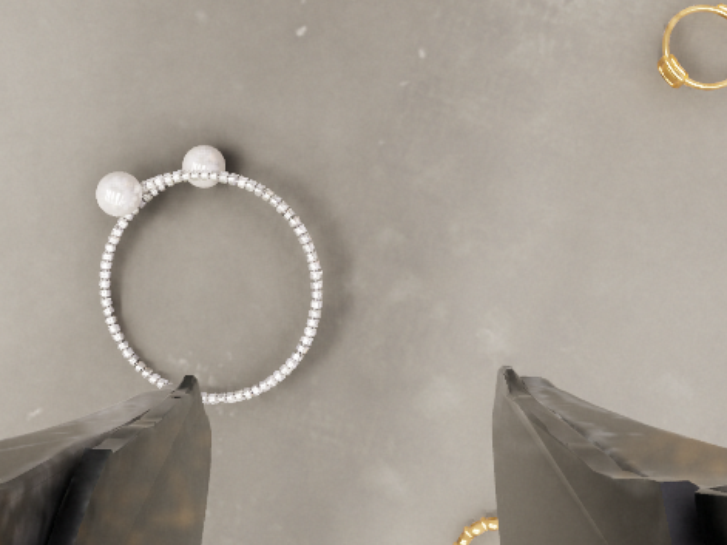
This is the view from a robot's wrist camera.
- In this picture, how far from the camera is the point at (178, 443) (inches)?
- 4.7 in
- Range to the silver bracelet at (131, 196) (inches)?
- 11.1 in
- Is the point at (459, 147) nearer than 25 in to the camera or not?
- Yes
